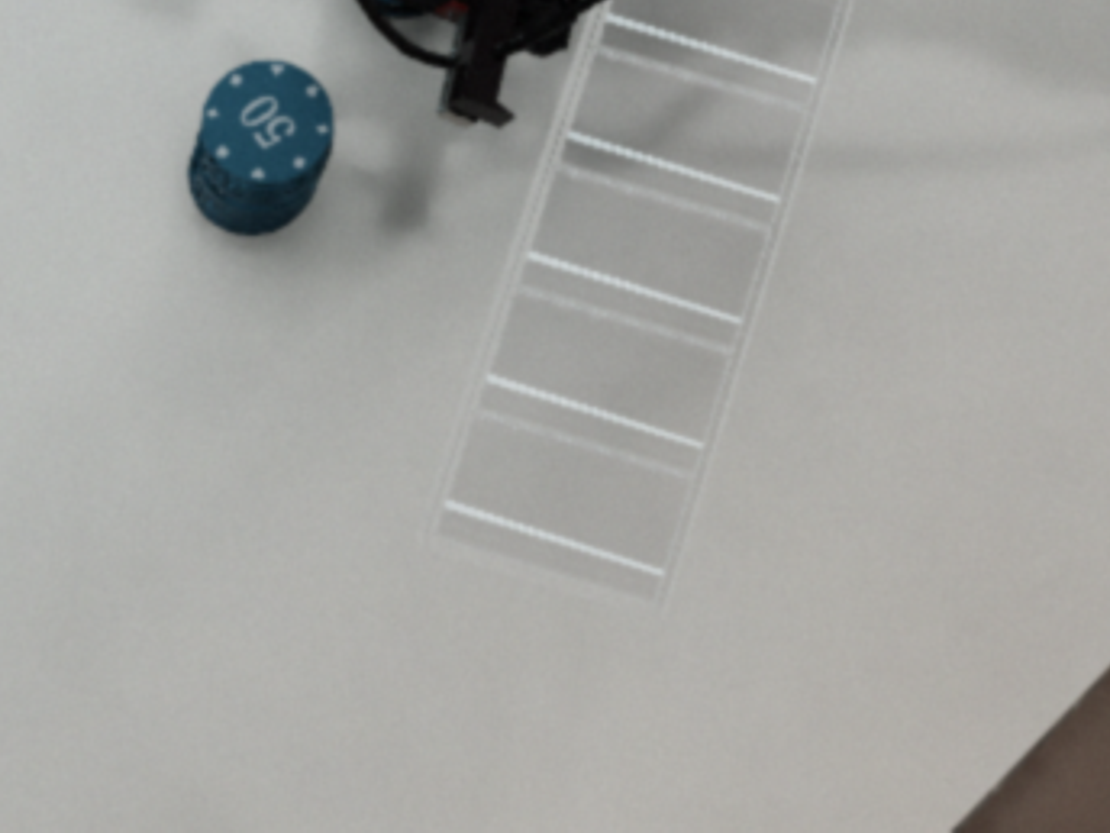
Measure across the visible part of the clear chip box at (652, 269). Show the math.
True size ≈ 7.5 cm
Edges: (516, 228), (761, 303)
Size in the image = √((761 - 516)² + (303 - 228)²) = 256 px
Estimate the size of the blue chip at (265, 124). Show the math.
True size ≈ 3.8 cm
Edges: (200, 124), (331, 124)
Size in the image = 331 - 200 = 131 px
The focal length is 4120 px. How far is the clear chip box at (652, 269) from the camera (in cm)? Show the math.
Distance = focal length · true size / size in the image = 4120 · 7.5 / 256 = 120.7 cm
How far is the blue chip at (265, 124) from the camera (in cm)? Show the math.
Distance = focal length · true size / size in the image = 4120 · 3.8 / 131 = 119.5 cm
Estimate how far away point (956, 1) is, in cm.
127.1
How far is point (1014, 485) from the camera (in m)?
1.214
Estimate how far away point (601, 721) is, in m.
1.187
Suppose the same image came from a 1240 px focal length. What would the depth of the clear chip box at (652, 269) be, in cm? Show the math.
Distance = focal length · true size / size in the image = 1240 · 7.5 / 256 = 36.3 cm
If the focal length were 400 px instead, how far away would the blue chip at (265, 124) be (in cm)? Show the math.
Distance = focal length · true size / size in the image = 400 · 3.8 / 131 = 11.6 cm
